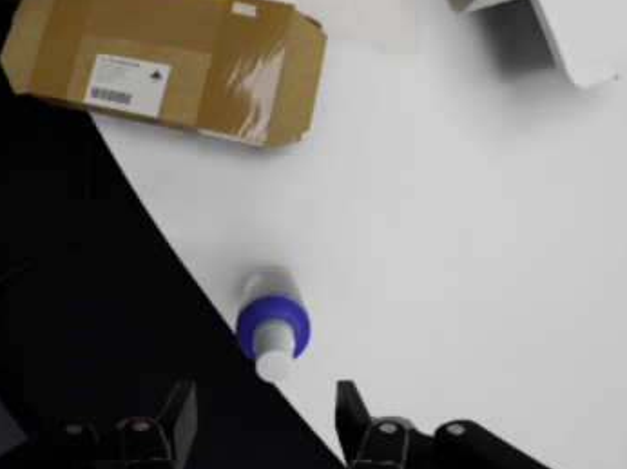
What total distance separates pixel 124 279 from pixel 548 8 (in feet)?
3.715

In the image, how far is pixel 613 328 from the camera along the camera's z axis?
446 mm

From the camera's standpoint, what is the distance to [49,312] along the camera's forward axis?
3.424 feet

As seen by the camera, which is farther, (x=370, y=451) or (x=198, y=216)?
(x=198, y=216)

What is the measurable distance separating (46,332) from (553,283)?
128.6 cm

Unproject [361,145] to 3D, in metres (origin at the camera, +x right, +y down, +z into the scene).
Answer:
(0.048, -0.086, 0.389)

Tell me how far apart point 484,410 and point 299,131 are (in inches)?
15.13

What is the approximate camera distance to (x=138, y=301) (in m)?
1.071

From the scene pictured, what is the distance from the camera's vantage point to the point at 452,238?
0.407 metres

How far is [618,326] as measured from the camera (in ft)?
1.469

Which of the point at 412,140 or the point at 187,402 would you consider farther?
the point at 412,140

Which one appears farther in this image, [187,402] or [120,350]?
[120,350]

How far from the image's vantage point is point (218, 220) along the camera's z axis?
1.246 feet

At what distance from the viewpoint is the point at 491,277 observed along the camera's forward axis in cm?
41.6

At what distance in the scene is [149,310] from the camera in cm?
107.6

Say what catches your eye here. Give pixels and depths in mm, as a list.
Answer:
- white container lid (615,15): 287 mm
- brown cardboard box (171,76): 313 mm
- flat off-white sheet (376,9): 378 mm

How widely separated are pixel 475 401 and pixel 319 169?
32.3 centimetres

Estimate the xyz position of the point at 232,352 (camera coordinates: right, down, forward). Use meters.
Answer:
(-0.220, 0.341, 1.110)
